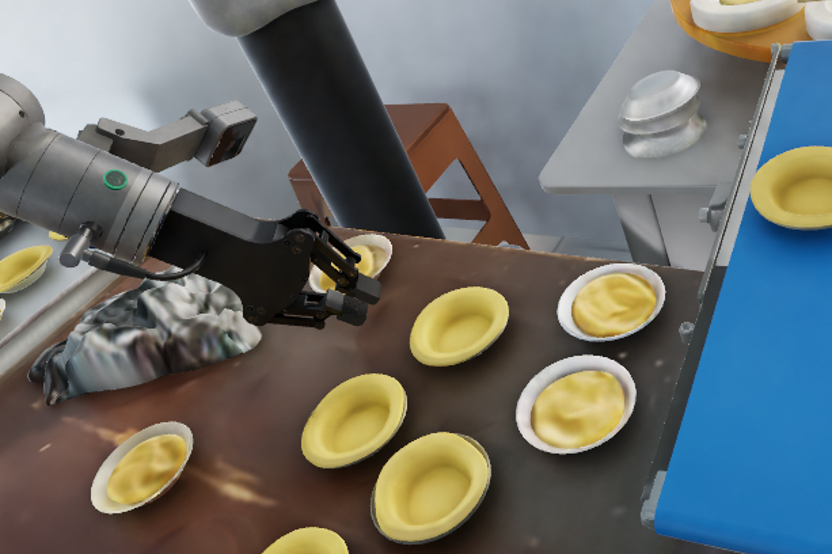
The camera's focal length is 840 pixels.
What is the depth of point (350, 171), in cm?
108.8
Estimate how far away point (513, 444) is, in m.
0.52
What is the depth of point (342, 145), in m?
1.07
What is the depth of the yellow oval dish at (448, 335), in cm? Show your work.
Real size ~ 7.6 cm
Edge pixels: (422, 362), (493, 290)
Size in the image = sqrt((493 - 422)**2 + (362 - 290)**2) = 101 px
Distance from the camera = focal length * real size / size in the image = 840 * 7.6 / 101 = 63.2 cm
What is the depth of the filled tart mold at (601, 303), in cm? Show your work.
Real size ~ 7.5 cm
Edge pixels: (557, 315), (664, 288)
Size in the image = sqrt((664 - 557)**2 + (315 - 288)**2) = 110 px
Distance from the camera = focal length * real size / size in the image = 840 * 7.5 / 110 = 57.3 cm
